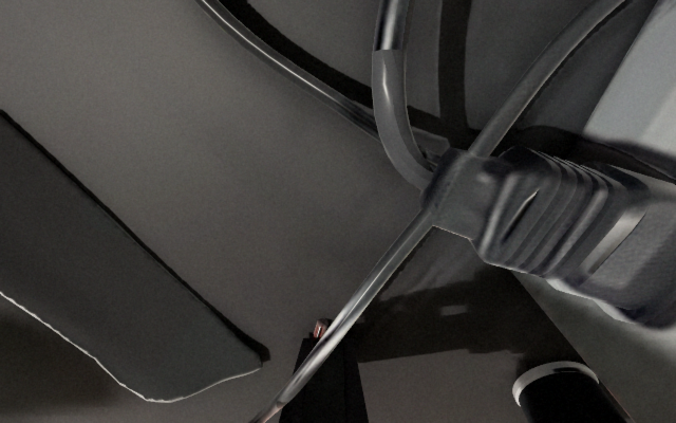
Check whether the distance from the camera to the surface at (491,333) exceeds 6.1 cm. Yes
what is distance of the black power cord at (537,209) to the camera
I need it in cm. About 5 cm
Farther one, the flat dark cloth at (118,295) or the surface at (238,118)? The flat dark cloth at (118,295)
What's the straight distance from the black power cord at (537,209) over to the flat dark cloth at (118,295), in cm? About 15 cm
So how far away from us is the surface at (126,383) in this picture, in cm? About 15 cm
